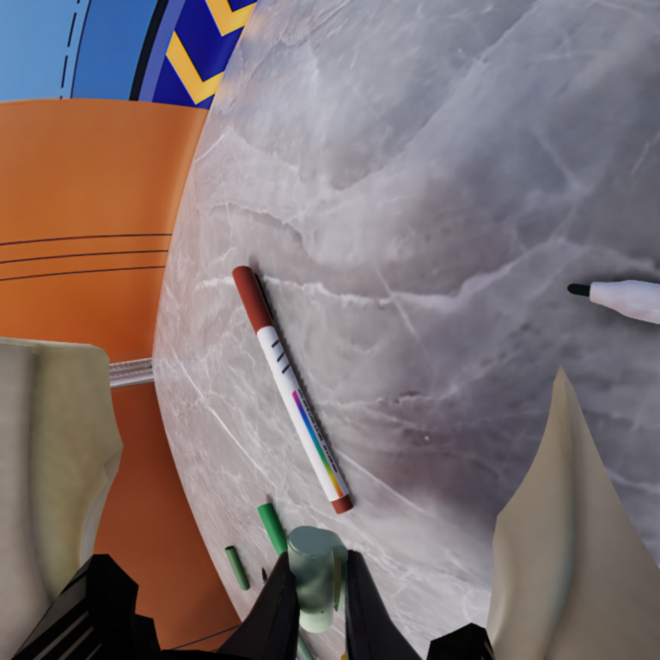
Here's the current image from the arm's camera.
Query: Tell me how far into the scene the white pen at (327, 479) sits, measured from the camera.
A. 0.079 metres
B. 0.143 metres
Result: B
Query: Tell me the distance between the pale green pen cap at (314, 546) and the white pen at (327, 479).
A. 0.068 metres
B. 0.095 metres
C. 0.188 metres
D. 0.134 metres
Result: A
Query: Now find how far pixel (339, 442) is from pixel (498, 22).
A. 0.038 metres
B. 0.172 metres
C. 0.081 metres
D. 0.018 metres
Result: B
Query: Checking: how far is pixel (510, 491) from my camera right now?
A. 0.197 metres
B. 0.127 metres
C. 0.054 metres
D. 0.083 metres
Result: D
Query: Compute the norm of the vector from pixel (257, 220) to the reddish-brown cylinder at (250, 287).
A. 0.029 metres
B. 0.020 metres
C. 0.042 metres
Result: C
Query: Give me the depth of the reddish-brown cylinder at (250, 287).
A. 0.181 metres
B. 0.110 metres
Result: A
